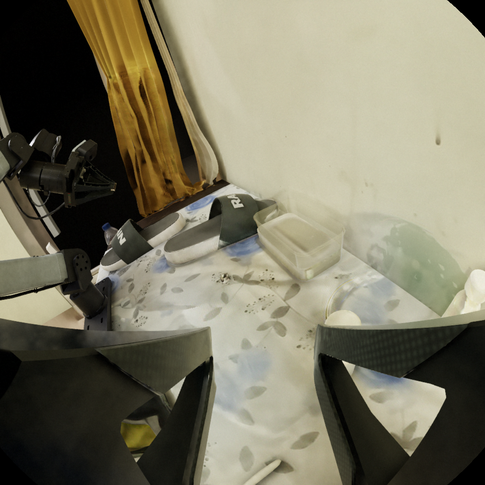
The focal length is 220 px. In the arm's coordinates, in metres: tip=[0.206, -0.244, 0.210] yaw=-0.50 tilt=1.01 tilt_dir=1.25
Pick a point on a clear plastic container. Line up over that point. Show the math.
Clear plastic container: pixel (306, 230)
Spot straight below the gripper: (298, 415)
Offset right in the image ~ 0.068 m
Offset up in the image ~ 0.290 m
Image right, in the arm's axes = (cos(yaw), sin(yaw)) = (cos(-0.50), sin(-0.50)) = (0.878, -0.479)
Image up, in the arm's axes = (-sin(yaw), cos(yaw)) = (0.479, 0.878)
Move = offset right * image right + offset up * image up = 0.068 * (0.878, -0.479) + 0.290 * (0.479, 0.878) = (0.199, 0.222) m
New position = tip + move = (0.206, -0.244) + (0.199, 0.222) = (0.405, -0.022) m
Distance to move = sqrt(0.199**2 + 0.222**2) = 0.298 m
Lined up to begin with (within 0.02 m)? 0.298 >= 0.02, so no
